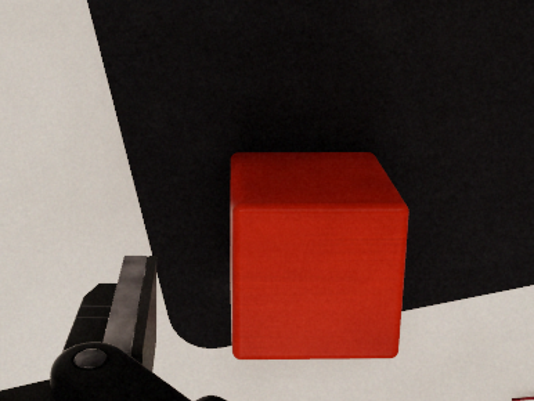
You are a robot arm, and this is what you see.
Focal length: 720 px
What's the minimum gripper opening that fits around the red cube at (329, 282)?
2 inches
